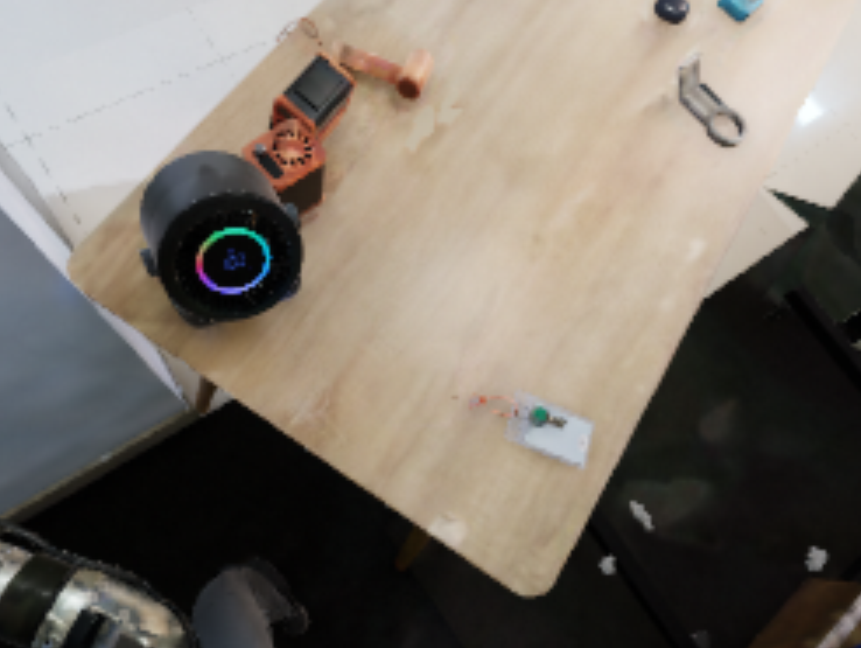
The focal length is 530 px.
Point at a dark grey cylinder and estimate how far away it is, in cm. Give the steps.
Location: (201, 232)
Opposite edges: (147, 272), (283, 204)
Size in pixels = √((283 - 147)² + (272 - 204)²) = 152 px
Real size ≈ 15.4 cm
Distance = focal length · real size / size in pixels = 530 · 15.4 / 152 = 53.7 cm
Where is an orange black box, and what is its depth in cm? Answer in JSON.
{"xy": [327, 96], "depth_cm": 64.4}
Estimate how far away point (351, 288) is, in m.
0.681
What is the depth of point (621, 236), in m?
0.760
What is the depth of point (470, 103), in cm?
77.7
